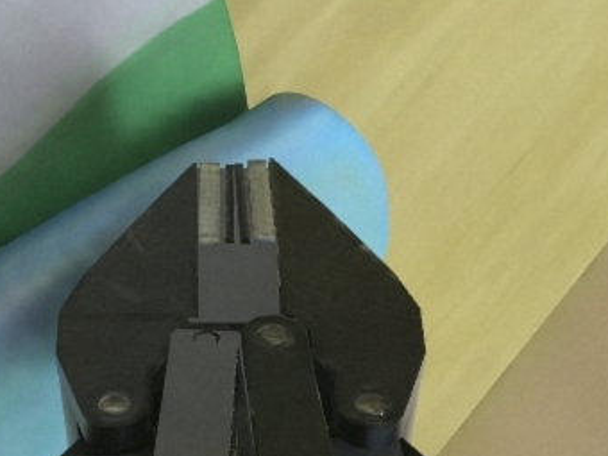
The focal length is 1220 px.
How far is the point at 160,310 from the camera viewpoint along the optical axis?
0.151 m

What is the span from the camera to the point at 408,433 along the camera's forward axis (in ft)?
0.501

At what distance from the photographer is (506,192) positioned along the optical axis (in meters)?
0.442

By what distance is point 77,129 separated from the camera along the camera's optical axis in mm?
196

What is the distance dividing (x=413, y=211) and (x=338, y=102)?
0.068 m

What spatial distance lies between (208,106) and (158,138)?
0.013 meters

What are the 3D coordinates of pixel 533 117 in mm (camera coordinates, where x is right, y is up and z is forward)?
(80, 39, 432)

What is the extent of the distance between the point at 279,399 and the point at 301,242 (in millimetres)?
30

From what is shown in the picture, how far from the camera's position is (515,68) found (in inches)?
16.11

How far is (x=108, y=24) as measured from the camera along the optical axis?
0.656 feet

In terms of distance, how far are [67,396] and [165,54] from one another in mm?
85

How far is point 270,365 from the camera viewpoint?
14.3 centimetres

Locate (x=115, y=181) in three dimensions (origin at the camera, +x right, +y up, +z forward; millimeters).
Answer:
(-31, 8, 202)

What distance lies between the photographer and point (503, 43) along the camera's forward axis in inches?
15.61

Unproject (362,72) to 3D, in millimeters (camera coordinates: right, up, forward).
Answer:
(16, 44, 347)

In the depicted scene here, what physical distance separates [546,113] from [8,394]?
0.300 meters

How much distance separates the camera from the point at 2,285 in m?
0.179
